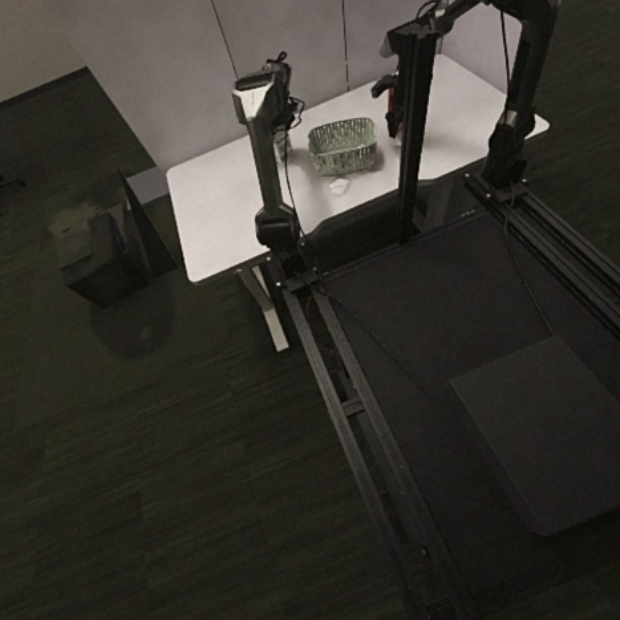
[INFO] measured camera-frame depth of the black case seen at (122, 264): 1.8 m.
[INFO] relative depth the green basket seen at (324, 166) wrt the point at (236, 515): -0.3 m.
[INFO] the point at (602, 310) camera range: 0.7 m.
